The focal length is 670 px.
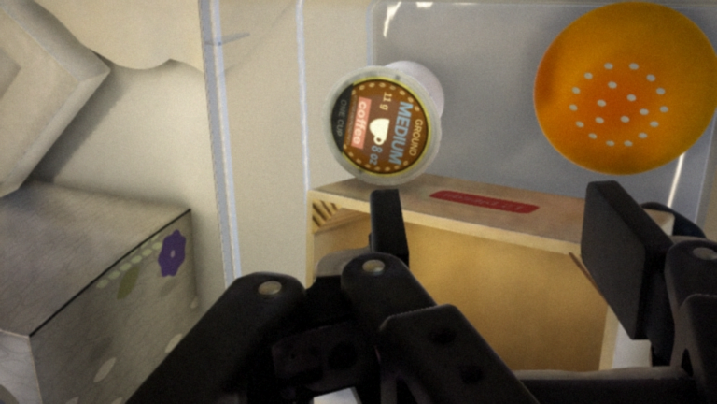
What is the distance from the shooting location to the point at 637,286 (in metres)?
0.134

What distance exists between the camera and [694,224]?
27.4 centimetres

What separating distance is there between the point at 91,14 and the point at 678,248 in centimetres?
30.4

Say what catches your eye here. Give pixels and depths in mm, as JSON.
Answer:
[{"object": "coffee pod", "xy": [391, 108], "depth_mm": 271}, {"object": "orange dotted disc", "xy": [635, 111], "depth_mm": 265}]

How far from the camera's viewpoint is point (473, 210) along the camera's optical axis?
9.98 inches

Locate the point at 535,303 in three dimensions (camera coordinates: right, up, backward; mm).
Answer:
(77, -44, -293)

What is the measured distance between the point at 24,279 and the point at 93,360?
5.0 centimetres

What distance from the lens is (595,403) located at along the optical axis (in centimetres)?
9.0

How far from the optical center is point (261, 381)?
0.393ft

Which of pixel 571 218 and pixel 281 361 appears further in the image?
pixel 571 218

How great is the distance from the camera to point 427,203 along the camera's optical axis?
264 millimetres

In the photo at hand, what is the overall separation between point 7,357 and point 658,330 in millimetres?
262

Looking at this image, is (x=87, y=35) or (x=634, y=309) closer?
(x=634, y=309)

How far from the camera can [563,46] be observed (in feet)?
0.895

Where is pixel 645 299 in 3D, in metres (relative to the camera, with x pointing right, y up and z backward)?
(0.057, -0.019, -0.133)

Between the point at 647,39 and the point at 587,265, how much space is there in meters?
0.132

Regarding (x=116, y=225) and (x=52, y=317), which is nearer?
(x=52, y=317)

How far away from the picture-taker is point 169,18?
1.066 ft
